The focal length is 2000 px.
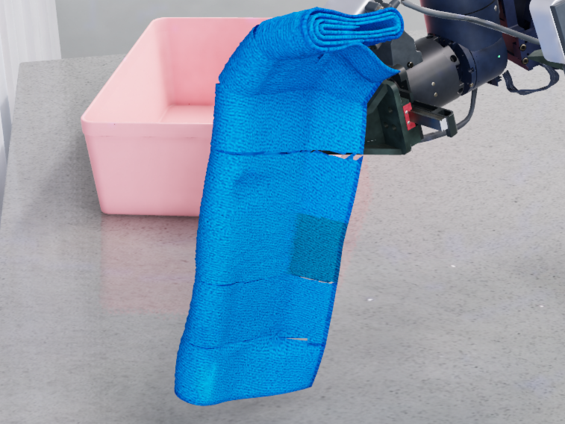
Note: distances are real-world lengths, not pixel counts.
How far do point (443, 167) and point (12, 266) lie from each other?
454 mm

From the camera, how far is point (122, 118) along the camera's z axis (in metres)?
2.06

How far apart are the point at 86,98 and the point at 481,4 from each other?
2.590ft

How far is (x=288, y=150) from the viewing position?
4.977 feet

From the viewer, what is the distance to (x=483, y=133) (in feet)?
6.91

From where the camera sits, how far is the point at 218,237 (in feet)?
4.91

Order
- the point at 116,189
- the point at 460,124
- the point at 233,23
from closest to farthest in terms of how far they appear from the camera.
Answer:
1. the point at 460,124
2. the point at 116,189
3. the point at 233,23

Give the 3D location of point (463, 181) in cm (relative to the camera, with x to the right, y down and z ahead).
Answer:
(18.0, -3.1, 199.6)

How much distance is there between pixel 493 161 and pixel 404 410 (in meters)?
0.51

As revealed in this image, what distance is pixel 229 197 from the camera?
1.49 metres

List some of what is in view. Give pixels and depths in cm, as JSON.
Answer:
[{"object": "blue towel", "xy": [246, 273], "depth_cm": 152.4}]

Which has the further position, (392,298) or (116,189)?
(116,189)

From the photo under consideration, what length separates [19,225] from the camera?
1958mm

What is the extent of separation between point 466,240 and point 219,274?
1.400 ft

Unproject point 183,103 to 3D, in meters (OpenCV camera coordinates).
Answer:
(-0.109, -0.121, 2.223)

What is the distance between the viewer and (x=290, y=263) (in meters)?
1.56

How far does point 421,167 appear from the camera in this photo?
2.03m

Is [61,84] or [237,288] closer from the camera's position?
[237,288]
